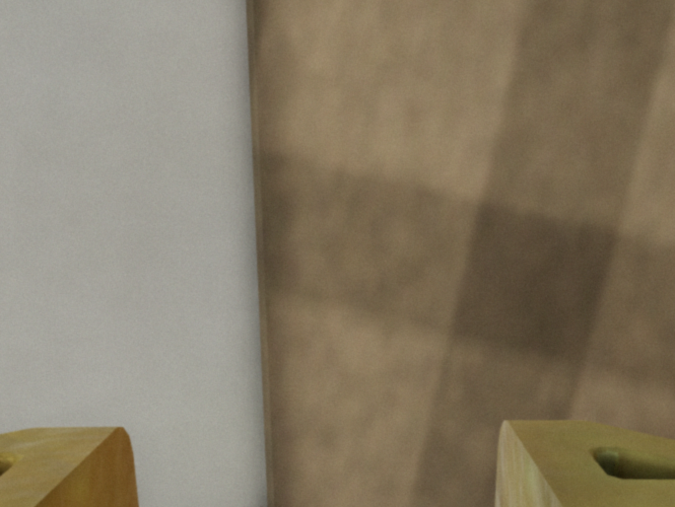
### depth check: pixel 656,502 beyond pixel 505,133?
no

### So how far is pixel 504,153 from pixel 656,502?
7.2 centimetres

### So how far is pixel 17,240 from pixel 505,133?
5.6 centimetres

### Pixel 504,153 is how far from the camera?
12.3 centimetres

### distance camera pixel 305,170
12.7 centimetres

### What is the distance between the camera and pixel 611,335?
12.5 centimetres

